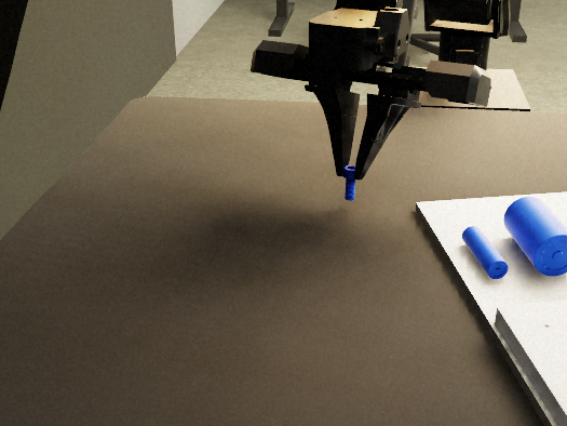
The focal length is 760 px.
sensor-to-point at [176, 183] distance	68.6 centimetres
depth to the blue thin rod located at [473, 235]	56.0 centimetres
direct distance the blue thick cylinder located at [551, 254]–the blue thin rod located at [473, 235]	5.6 centimetres
depth of the blue thick cylinder located at [551, 254]	52.8 centimetres
the point at [106, 400] vs the point at [555, 261] nearer	the point at [106, 400]
measured depth of the point at [280, 136]	77.8 centimetres
3D distance between the point at [176, 183] and the point at [113, 390]	27.3 centimetres
